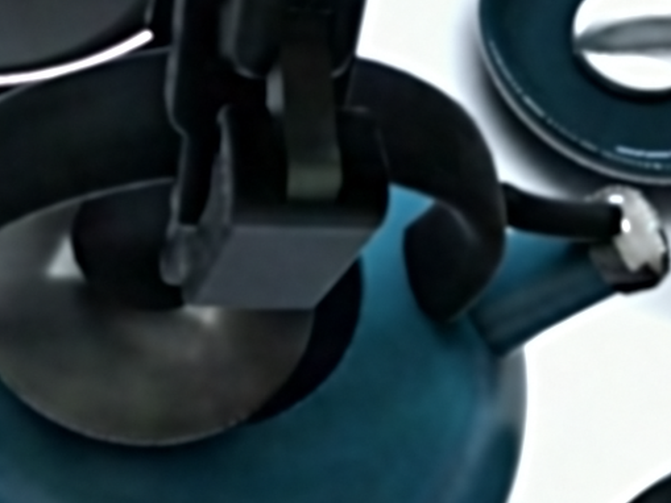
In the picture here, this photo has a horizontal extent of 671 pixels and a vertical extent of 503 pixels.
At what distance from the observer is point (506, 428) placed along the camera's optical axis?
425 millimetres

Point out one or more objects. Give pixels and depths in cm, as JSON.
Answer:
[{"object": "white knob", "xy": [659, 53], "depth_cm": 56.7}]

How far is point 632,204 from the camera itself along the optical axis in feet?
1.313

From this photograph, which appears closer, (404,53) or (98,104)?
(98,104)

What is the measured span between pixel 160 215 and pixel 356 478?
87mm

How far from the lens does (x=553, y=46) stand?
0.574m

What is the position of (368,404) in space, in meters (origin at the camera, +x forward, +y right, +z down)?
(0.388, 0.009, 0.041)

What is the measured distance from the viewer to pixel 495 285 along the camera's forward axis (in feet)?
1.353

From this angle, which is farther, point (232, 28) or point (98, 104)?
point (98, 104)

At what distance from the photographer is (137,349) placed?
0.369 m

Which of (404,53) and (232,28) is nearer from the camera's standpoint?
(232,28)

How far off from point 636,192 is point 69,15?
0.795 ft

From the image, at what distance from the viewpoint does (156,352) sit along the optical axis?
0.370 meters

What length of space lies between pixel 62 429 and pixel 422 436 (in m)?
0.097

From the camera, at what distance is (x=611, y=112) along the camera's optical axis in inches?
22.13

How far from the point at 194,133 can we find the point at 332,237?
4.9 centimetres

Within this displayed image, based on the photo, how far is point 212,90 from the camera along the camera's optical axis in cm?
28.4

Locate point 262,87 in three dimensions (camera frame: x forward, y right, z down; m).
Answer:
(0.288, -0.014, -0.032)
